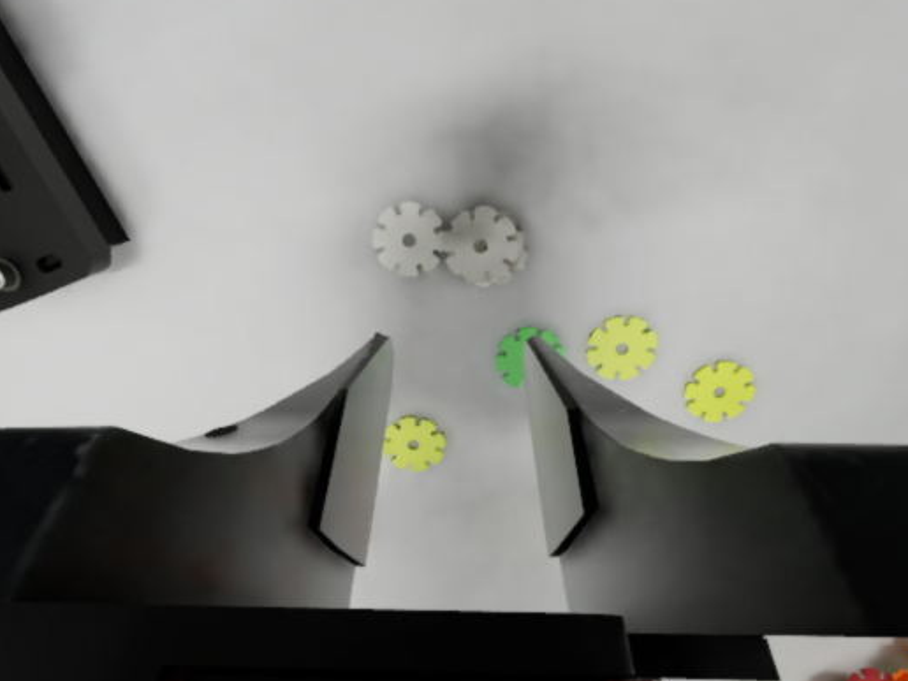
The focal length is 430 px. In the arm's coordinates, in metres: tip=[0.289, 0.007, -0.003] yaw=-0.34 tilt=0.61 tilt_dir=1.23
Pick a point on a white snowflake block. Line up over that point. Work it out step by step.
White snowflake block: at (426, 234)
Where the gripper would land: (456, 288)
Offset right in the picture ≈ -0.013 m
Offset up in the picture ≈ 0.025 m
Picture right, in the arm's axes = (cos(yaw), sin(yaw)) = (cos(-0.34), sin(-0.34)) = (0.943, -0.333)
Picture up, in the arm's axes = (-sin(yaw), cos(yaw)) = (0.333, 0.943)
Move = offset right × picture right + offset up × picture up = -0.013 × (0.943, -0.333) + 0.025 × (0.333, 0.943) = (-0.004, 0.028) m
Target = tip + move = (0.289, 0.007) + (-0.004, 0.028) = (0.285, 0.035) m
Length of the move = √((-0.004)² + 0.028²) = 0.028 m
Already lined up (within 0.02 m)? 0.028 ≥ 0.02, so no
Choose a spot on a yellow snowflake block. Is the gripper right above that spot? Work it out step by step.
Yellow snowflake block: at (613, 324)
Where the gripper would land: (456, 288)
Offset right in the picture ≈ 0.070 m
Offset up in the picture ≈ -0.015 m
Picture right, in the arm's axes = (cos(yaw), sin(yaw)) = (cos(-0.34), sin(-0.34)) = (0.943, -0.333)
Picture up, in the arm's axes = (-sin(yaw), cos(yaw)) = (0.333, 0.943)
Move = offset right × picture right + offset up × picture up = 0.070 × (0.943, -0.333) + (-0.015) × (0.333, 0.943) = (0.061, -0.037) m
Target = tip + move = (0.289, 0.007) + (0.061, -0.037) = (0.350, -0.030) m
Length of the move = √(0.061² + (-0.037)²) = 0.071 m
Lined up (within 0.02 m)? 0.071 ≥ 0.02, so no
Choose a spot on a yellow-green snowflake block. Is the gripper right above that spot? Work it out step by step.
Yellow-green snowflake block: at (708, 384)
Where the gripper would land: (456, 288)
Offset right in the picture ≈ 0.118 m
Offset up in the picture ≈ -0.045 m
Picture right, in the arm's axes = (cos(yaw), sin(yaw)) = (cos(-0.34), sin(-0.34)) = (0.943, -0.333)
Picture up, in the arm's axes = (-sin(yaw), cos(yaw)) = (0.333, 0.943)
Move = offset right × picture right + offset up × picture up = 0.118 × (0.943, -0.333) + (-0.045) × (0.333, 0.943) = (0.096, -0.082) m
Target = tip + move = (0.289, 0.007) + (0.096, -0.082) = (0.385, -0.075) m
Length of the move = √(0.096² + (-0.082)²) = 0.126 m
Lined up (within 0.02 m)? 0.126 ≥ 0.02, so no
